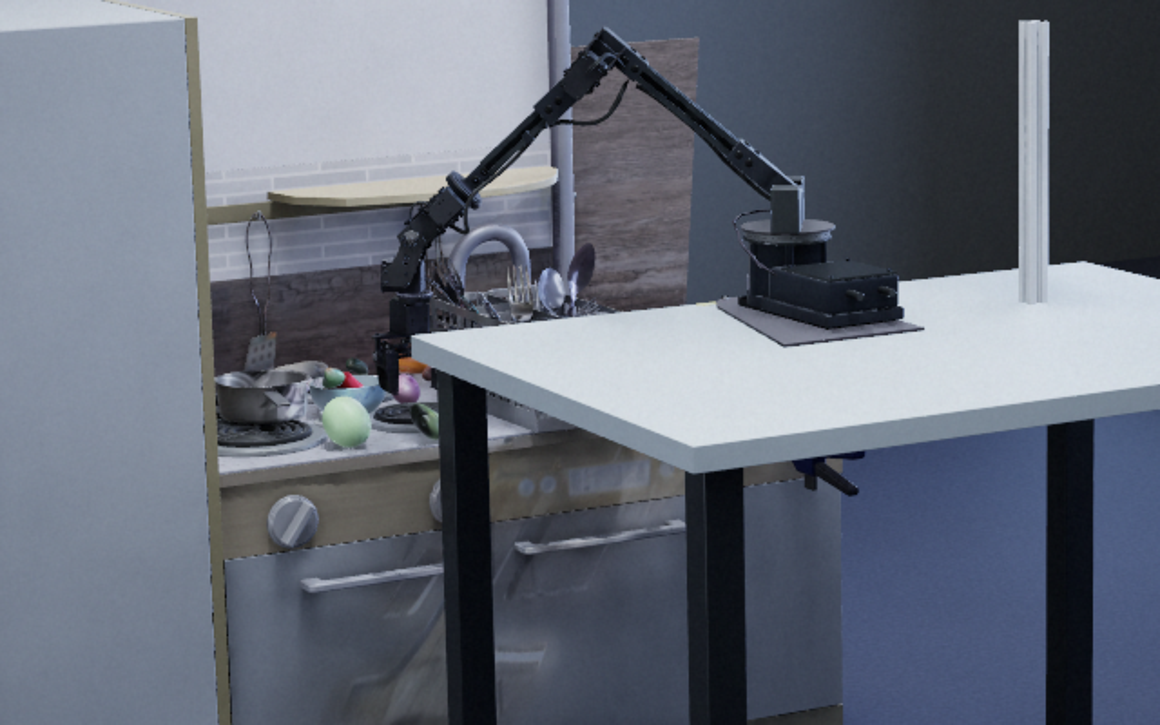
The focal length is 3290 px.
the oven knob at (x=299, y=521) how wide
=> roughly 0.06 m
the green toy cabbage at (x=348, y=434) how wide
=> roughly 0.05 m
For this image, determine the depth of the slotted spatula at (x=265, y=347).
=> roughly 3.94 m
